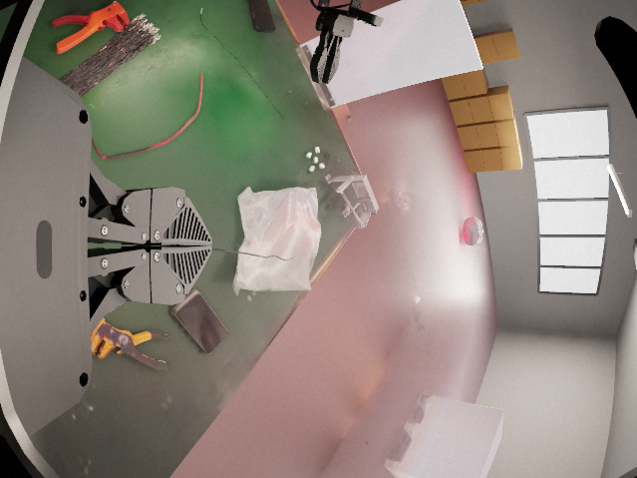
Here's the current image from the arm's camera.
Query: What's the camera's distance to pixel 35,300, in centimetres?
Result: Approx. 5.1 cm
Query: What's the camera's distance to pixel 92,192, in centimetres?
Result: Approx. 9.8 cm
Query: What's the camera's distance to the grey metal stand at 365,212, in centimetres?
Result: Approx. 97.9 cm
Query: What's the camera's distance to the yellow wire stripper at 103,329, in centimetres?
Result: Approx. 48.4 cm
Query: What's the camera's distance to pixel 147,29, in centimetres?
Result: Approx. 52.3 cm
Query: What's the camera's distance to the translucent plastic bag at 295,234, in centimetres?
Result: Approx. 79.0 cm
